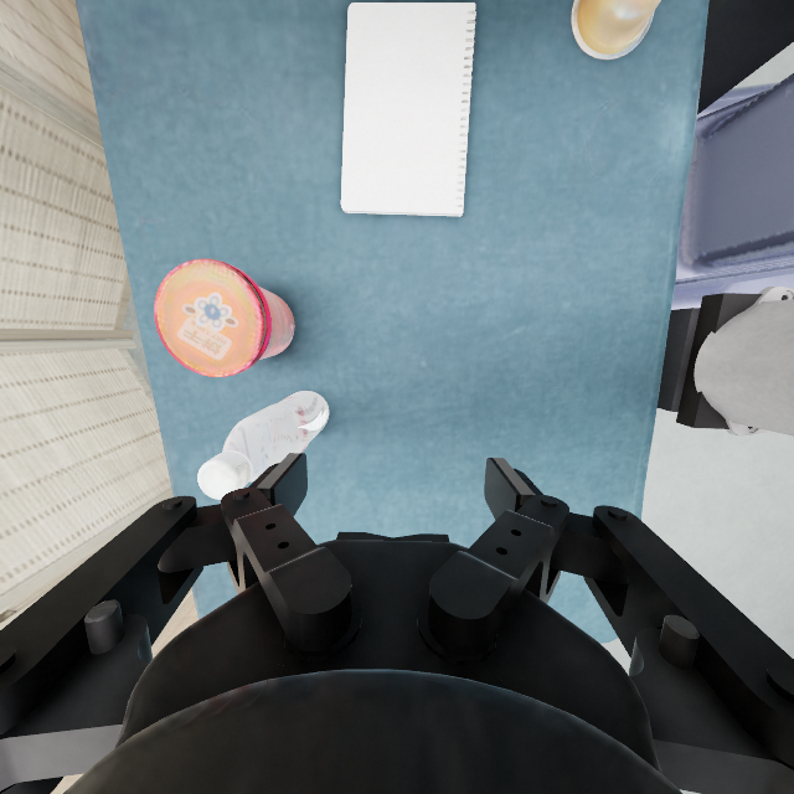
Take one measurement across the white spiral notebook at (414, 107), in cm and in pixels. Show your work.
Real span ≈ 14.4 cm
Edge pixels: (345, 105), (468, 110)
Span in pixels = sqrt((468 - 345)^2 + (110 - 105)^2) = 123 px
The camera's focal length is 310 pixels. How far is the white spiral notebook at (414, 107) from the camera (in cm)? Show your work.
Distance = focal length * real span / span in pixels = 310 * 14.4 / 123 = 36.3 cm
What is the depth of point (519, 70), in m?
0.353
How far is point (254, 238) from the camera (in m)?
0.397
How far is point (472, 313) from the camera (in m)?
0.407
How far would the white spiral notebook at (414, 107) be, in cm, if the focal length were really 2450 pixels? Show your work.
Distance = focal length * real span / span in pixels = 2450 * 14.4 / 123 = 286.8 cm
